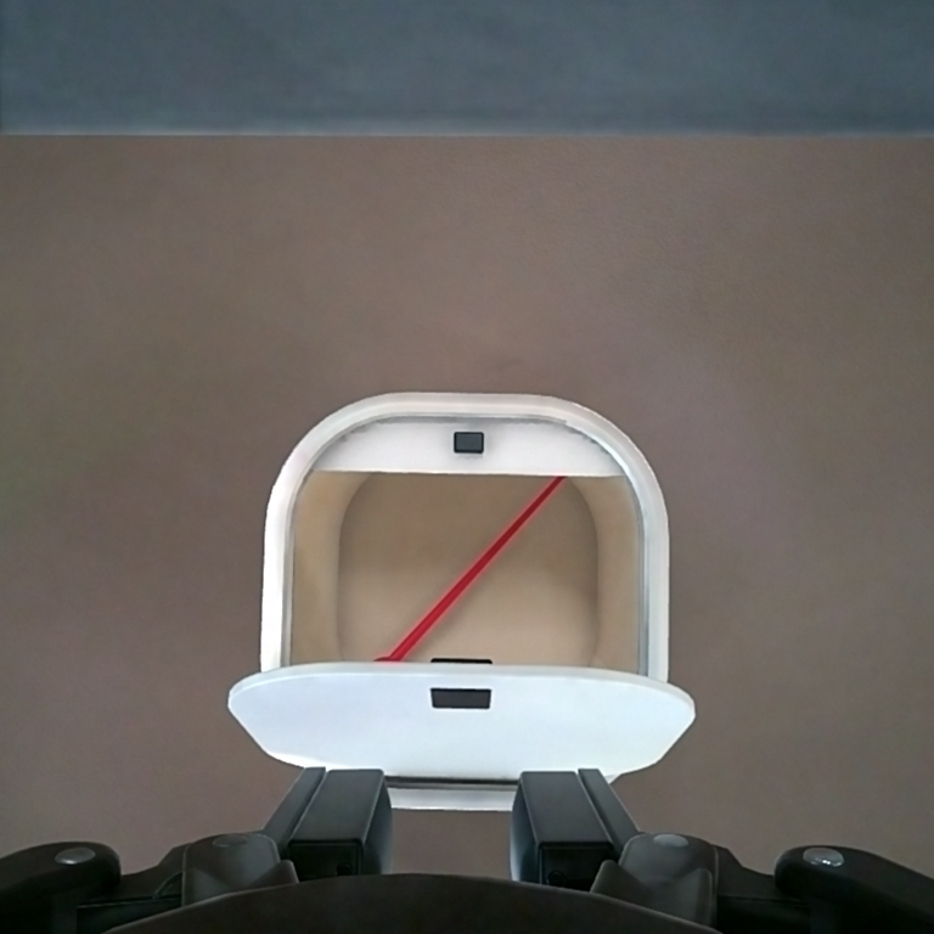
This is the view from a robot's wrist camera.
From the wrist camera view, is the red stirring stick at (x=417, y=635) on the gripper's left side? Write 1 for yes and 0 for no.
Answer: 1
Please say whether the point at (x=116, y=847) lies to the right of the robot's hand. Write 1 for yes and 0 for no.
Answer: 0
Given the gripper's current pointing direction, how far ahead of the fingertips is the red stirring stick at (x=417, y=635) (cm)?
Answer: Approximately 23.1 cm
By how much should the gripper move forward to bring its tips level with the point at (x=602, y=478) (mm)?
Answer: Approximately 188 mm
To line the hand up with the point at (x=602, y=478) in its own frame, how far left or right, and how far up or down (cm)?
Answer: Right: 5.5 cm and up: 7.8 cm
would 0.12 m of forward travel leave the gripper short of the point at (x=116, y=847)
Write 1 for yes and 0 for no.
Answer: 1
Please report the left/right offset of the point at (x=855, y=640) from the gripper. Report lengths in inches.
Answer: Right: 7.0 in
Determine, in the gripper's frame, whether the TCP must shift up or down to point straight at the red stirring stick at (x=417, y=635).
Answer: Up
